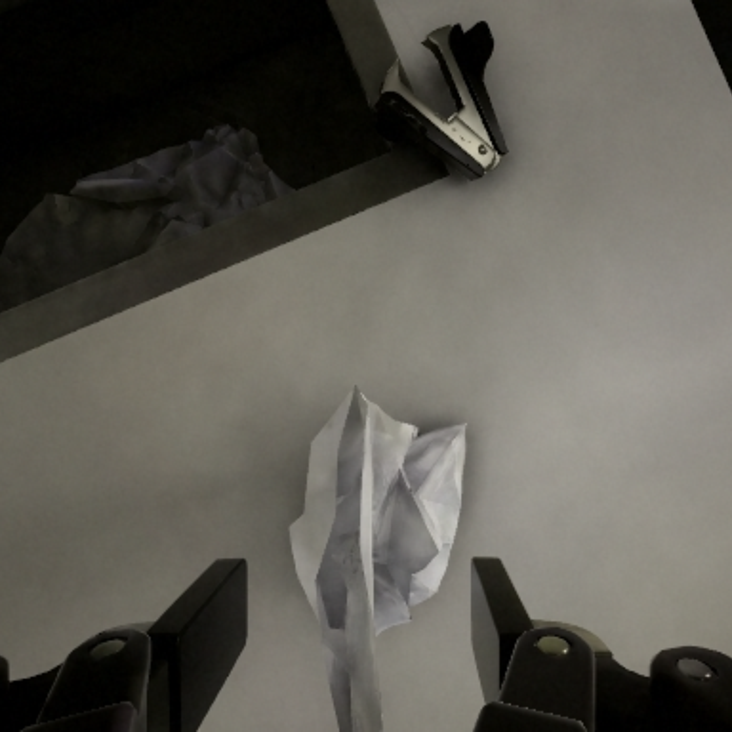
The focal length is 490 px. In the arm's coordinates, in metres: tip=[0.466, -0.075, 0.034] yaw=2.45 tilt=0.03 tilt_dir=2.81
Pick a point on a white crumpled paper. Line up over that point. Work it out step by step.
White crumpled paper: pixel (361, 582)
Spot straight below the gripper: (367, 542)
Error right in the picture ~ -0.002 m
Error up in the picture ~ -0.015 m
Picture right, in the arm's axes = (cos(yaw), sin(yaw)) = (cos(2.45), sin(2.45)) = (-0.770, 0.638)
Picture up, in the arm's axes = (-sin(yaw), cos(yaw)) = (-0.638, -0.770)
Move = error right * picture right + error up * picture up = -0.002 * (-0.770, 0.638) + (-0.015) * (-0.638, -0.770) = (0.011, 0.010) m
Target = tip + move = (0.466, -0.075) + (0.011, 0.010) = (0.477, -0.065) m
Length of the move = sqrt(0.011**2 + 0.010**2) = 0.015 m
Already lined up (within 0.02 m)? 0.015 < 0.02, so yes
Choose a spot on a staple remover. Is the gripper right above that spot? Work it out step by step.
Staple remover: pixel (481, 130)
Spot straight below the gripper: (367, 542)
Error right in the picture ~ 0.045 m
Error up in the picture ~ 0.156 m
Picture right, in the arm's axes = (cos(yaw), sin(yaw)) = (cos(2.45), sin(2.45)) = (-0.770, 0.638)
Picture up, in the arm's axes = (-sin(yaw), cos(yaw)) = (-0.638, -0.770)
Move = error right * picture right + error up * picture up = 0.045 * (-0.770, 0.638) + 0.156 * (-0.638, -0.770) = (-0.134, -0.091) m
Target = tip + move = (0.466, -0.075) + (-0.134, -0.091) = (0.332, -0.166) m
Length of the move = sqrt((-0.134)**2 + (-0.091)**2) = 0.162 m
Lined up (within 0.02 m)? 0.162 >= 0.02, so no
